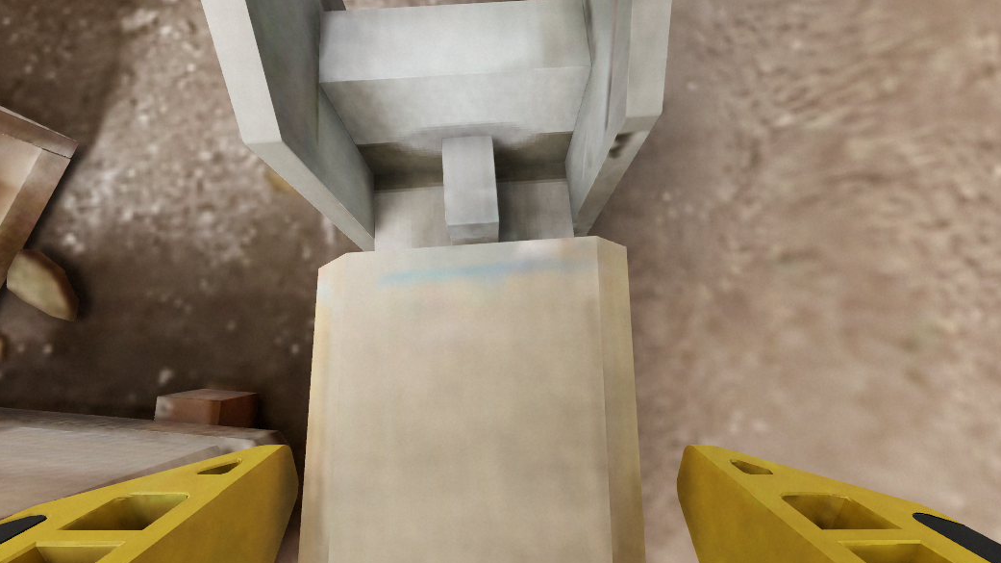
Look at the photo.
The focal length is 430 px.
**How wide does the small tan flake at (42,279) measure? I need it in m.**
approximately 0.019 meters

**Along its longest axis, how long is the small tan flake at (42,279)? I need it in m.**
approximately 0.034 meters

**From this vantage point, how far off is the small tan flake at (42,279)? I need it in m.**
approximately 0.182 meters

